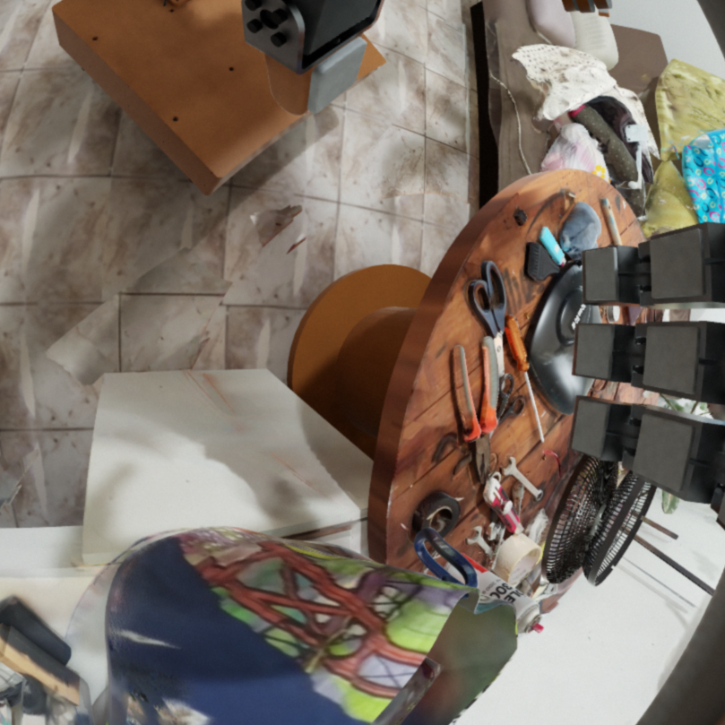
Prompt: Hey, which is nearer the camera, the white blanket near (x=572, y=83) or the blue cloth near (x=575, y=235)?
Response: blue cloth

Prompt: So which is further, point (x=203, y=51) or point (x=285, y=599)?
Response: point (x=203, y=51)

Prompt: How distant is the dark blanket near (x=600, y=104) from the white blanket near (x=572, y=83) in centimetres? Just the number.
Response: 13.3

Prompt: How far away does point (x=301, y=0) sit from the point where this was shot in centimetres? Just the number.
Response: 6.1

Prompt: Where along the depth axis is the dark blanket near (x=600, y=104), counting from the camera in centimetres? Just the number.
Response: 99.6

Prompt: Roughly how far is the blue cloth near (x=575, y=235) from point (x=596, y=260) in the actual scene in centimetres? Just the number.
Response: 43.4

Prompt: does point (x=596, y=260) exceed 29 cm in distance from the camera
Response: no

